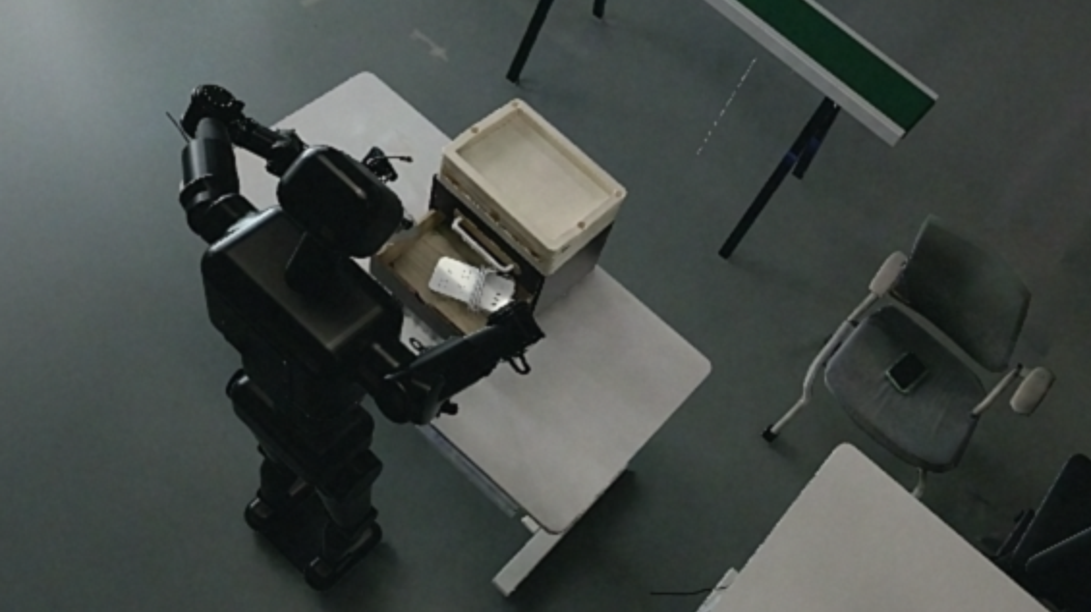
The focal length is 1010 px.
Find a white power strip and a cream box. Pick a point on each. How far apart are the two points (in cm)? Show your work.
White power strip: at (448, 278), depth ≈ 233.0 cm
Cream box: at (559, 194), depth ≈ 223.7 cm
Gap in the image plane ≈ 31.9 cm
Depth gap = 233.0 − 223.7 = 9.3 cm
Distance = √(gap in the image plane² + depth gap²) = √(31.9² + 9.3²) = 33.2 cm
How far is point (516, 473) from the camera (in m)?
2.197
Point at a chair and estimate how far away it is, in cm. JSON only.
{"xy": [925, 419], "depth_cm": 290.4}
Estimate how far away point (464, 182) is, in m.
2.219
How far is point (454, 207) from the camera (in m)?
2.296
